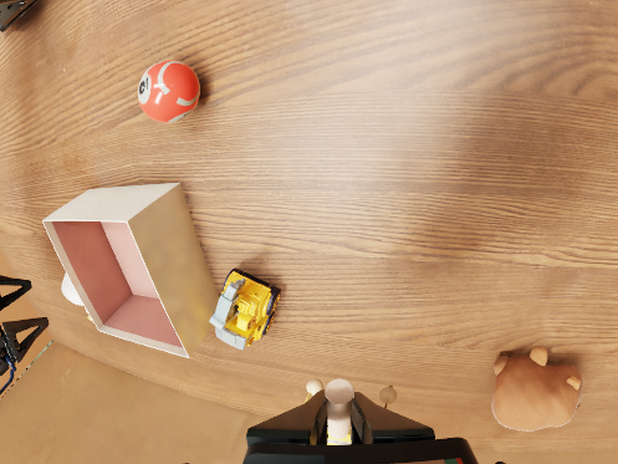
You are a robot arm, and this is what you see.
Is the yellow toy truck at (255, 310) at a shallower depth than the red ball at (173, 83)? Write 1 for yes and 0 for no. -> 0
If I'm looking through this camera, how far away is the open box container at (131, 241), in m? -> roughly 0.492 m
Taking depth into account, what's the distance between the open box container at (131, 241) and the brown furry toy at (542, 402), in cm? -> roughly 54.9 cm
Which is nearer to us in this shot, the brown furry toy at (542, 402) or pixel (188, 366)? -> the brown furry toy at (542, 402)
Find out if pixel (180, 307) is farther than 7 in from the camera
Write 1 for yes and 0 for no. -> 1
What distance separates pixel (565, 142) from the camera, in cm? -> roughly 24.6 cm
